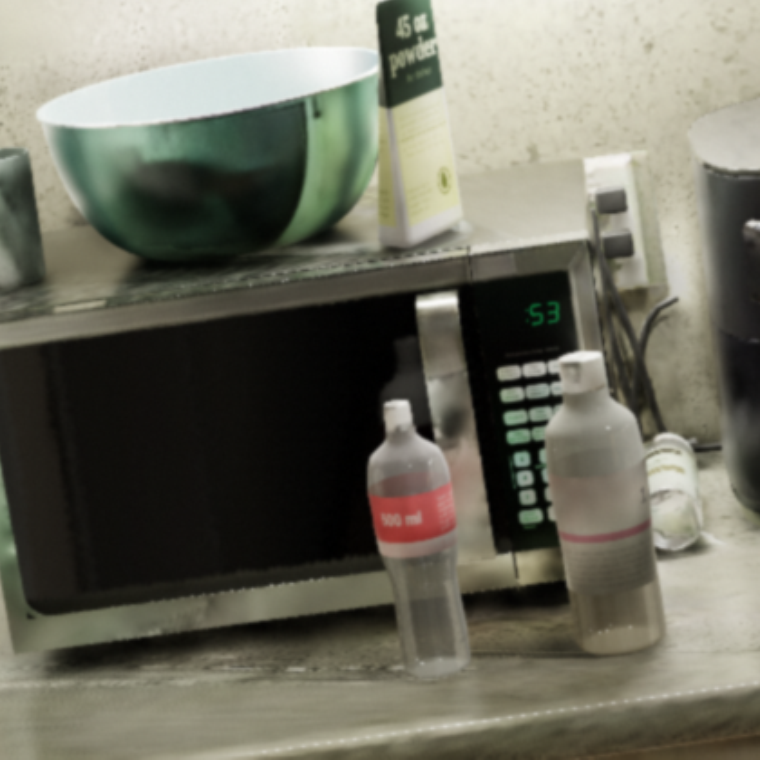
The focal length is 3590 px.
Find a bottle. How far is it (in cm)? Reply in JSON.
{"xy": [617, 623], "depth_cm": 256.2}
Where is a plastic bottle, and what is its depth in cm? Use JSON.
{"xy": [429, 549], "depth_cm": 255.5}
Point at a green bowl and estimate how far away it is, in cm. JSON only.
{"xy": [163, 174], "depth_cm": 269.1}
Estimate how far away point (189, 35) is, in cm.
299.8
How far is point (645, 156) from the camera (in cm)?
300.9
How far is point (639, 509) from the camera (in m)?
2.556
